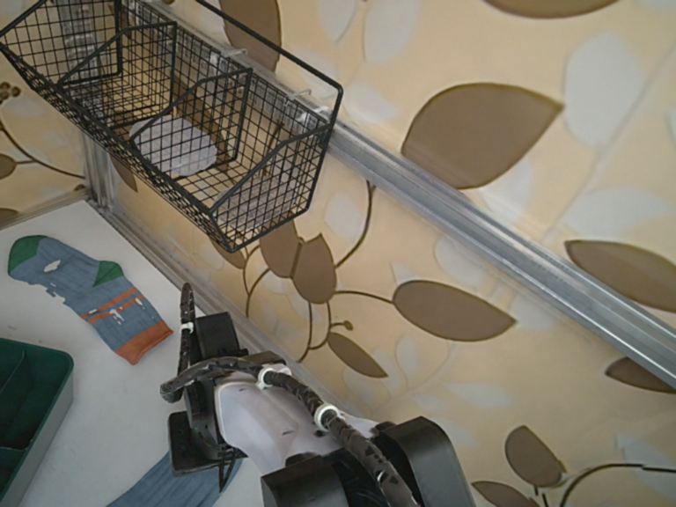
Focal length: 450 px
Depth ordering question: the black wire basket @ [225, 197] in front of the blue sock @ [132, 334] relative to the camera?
yep
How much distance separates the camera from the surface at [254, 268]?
74cm
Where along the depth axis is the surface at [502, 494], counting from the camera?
61cm
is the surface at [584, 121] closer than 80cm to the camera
yep
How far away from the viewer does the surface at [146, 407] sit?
63cm
